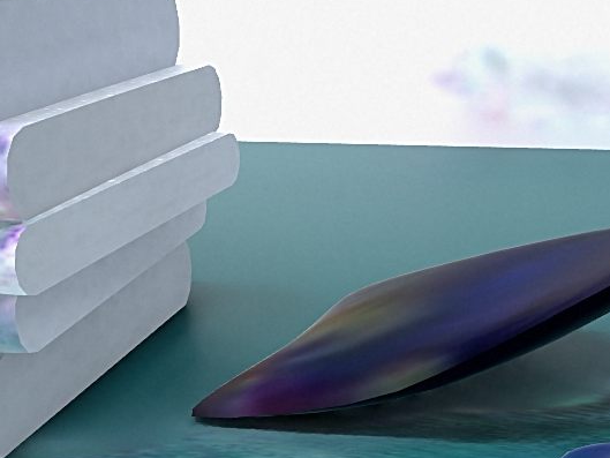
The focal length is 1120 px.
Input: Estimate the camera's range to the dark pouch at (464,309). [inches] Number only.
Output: 25.2
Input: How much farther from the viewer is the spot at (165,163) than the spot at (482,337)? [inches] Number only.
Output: 4.8
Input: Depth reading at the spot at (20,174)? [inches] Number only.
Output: 22.3
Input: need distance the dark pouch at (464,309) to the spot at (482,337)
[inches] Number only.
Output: 2.4
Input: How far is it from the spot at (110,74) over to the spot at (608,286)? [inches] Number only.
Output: 12.9
